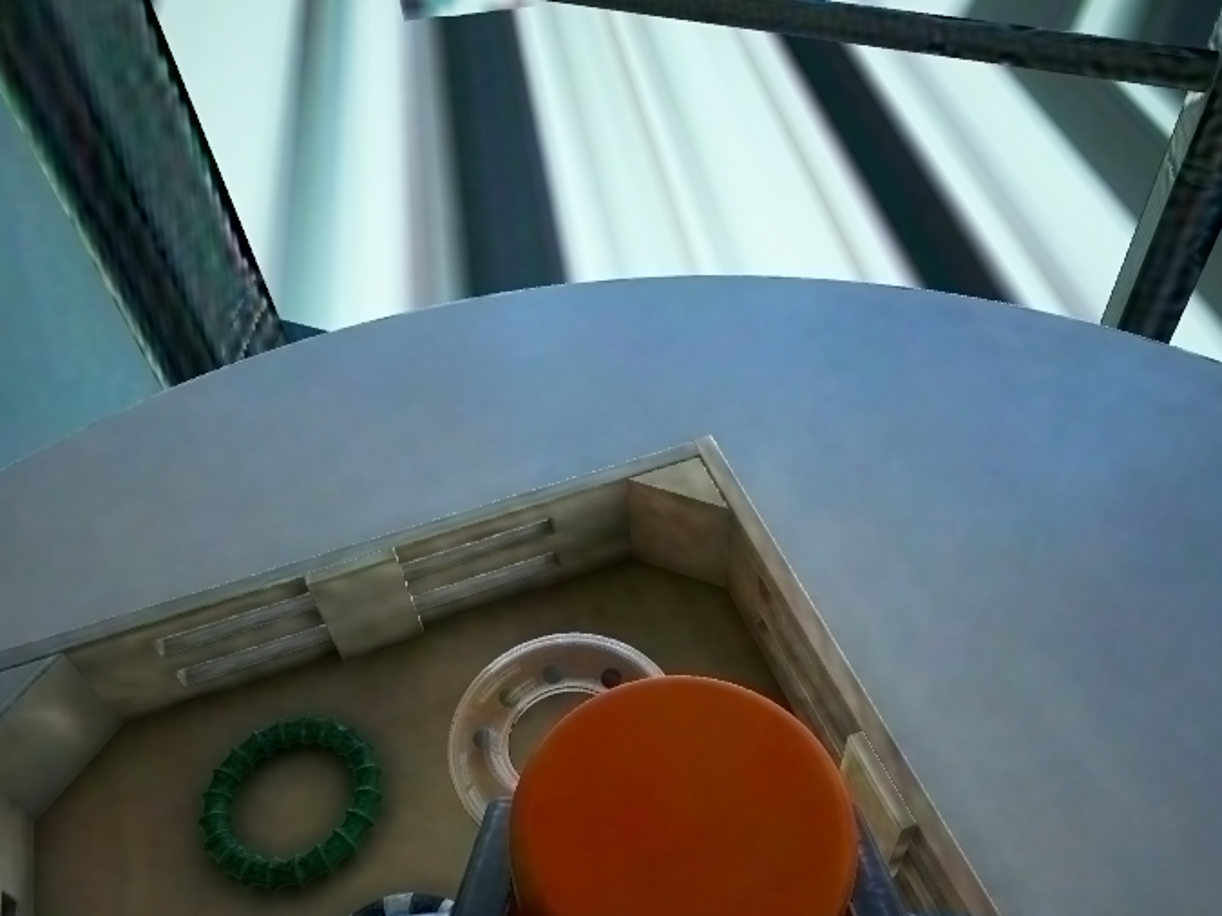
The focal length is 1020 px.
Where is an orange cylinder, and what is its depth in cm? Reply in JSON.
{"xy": [632, 915], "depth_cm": 10.7}
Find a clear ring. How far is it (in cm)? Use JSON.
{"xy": [469, 759], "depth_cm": 34.2}
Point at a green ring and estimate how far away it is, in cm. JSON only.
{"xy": [252, 864], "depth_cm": 33.5}
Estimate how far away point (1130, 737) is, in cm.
36.8
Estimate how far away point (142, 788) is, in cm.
36.3
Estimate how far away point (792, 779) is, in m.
0.117
